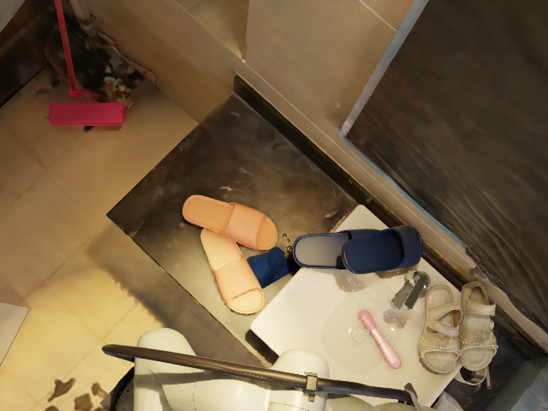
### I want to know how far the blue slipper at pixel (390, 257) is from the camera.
Estimated at 5.3 feet.

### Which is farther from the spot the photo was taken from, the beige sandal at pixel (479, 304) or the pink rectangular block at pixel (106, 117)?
The pink rectangular block lies farther out.

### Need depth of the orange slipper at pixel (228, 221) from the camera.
Maybe 5.8 feet.

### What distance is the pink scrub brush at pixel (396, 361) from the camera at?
It's about 5.5 feet away.

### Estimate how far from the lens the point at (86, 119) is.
Around 7.7 feet.

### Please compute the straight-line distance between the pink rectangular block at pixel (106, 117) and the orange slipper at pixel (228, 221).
It comes to 2.8 feet.

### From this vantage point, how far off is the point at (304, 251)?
5.4 feet, roughly.

